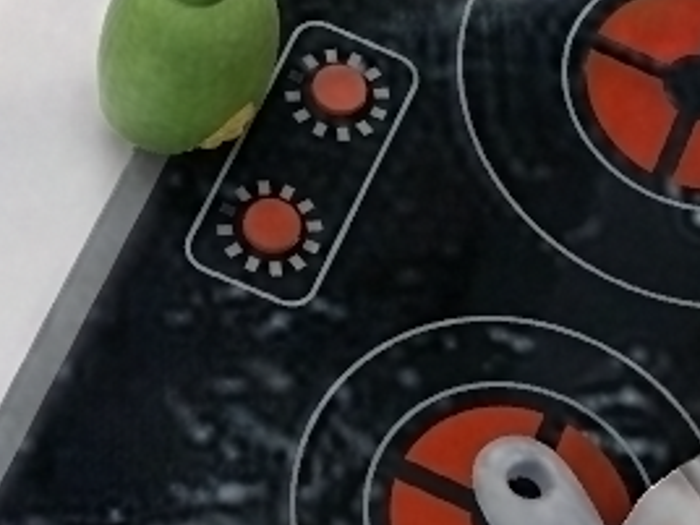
What is the distance between the camera and the point at (92, 398)? Give it in centimeters. Answer in JSON.
Answer: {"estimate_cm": 58.9}
Give me the depth of the point at (374, 241). Give it in centimeters. Answer in JSON.
Answer: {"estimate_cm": 61.6}
What depth would a depth sensor at the camera report for the point at (568, 330)? Give it in centimeters. Answer in JSON.
Answer: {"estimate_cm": 61.5}
How far apart are the point at (568, 330) and the point at (92, 398) in real space, point to point? Give it in centimeters. Answer in JSON.
Answer: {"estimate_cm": 10.0}
quick q: the point at (278, 272) under 100 cm from the cam? Answer in JSON.
Answer: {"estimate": true}
Along the viewing direction, how far away is the point at (625, 66)? Give it in centimeters. Answer in JSON.
Answer: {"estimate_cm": 64.6}
How much is the distance from the point at (178, 61) to the point at (374, 241)? Give it in centimeters. Answer in JSON.
Answer: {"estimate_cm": 6.1}
What's the 3D distance the point at (278, 272) to the point at (411, 293)? Give it in centimeters. Answer in JSON.
Answer: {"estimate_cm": 2.8}
